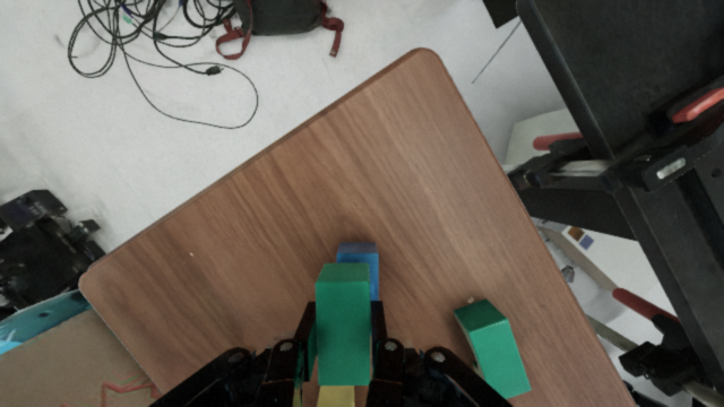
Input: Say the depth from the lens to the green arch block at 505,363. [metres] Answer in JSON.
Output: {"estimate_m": 0.173}
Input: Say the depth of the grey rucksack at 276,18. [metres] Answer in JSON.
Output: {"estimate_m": 0.801}
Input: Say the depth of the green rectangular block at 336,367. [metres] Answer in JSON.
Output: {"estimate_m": 0.131}
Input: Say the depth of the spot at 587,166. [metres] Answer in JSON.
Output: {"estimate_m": 0.207}
